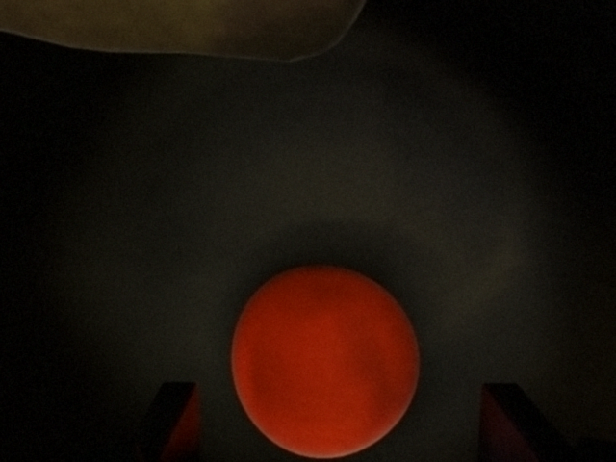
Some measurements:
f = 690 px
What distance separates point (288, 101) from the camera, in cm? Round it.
15 cm
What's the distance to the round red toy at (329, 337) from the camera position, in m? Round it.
0.15 m
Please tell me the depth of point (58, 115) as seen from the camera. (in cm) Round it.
14 cm
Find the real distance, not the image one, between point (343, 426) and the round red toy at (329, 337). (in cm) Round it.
2 cm
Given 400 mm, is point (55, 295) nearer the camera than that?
yes
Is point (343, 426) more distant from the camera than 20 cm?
no
